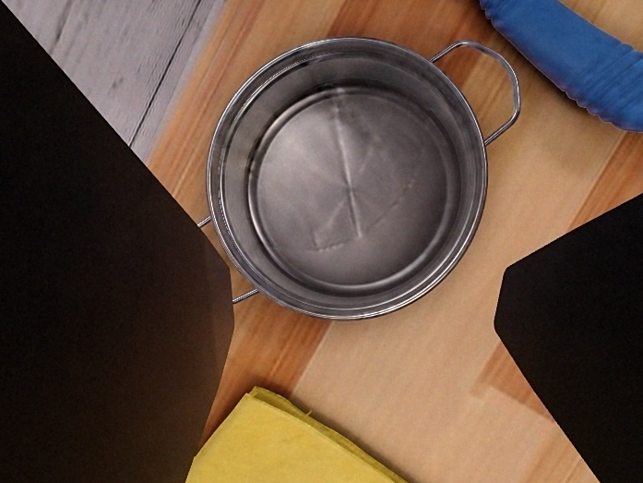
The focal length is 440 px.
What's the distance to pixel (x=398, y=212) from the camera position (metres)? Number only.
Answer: 0.176
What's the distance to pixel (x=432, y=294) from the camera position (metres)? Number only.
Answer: 0.175
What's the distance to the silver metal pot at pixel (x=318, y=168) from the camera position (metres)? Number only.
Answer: 0.183
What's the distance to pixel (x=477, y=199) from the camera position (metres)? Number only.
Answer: 0.144
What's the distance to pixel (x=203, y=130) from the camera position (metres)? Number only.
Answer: 0.196
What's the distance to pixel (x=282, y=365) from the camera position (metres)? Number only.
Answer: 0.187
